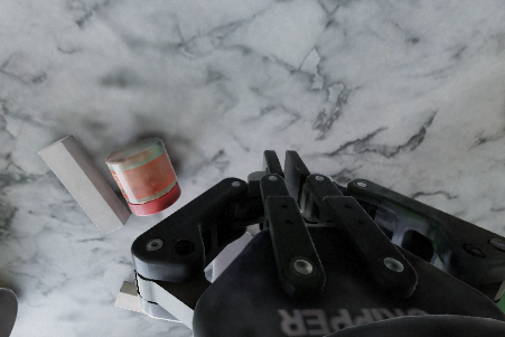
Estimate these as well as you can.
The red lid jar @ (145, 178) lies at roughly 7.7 inches from the camera.
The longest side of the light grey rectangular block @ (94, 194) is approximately 3.7 inches.
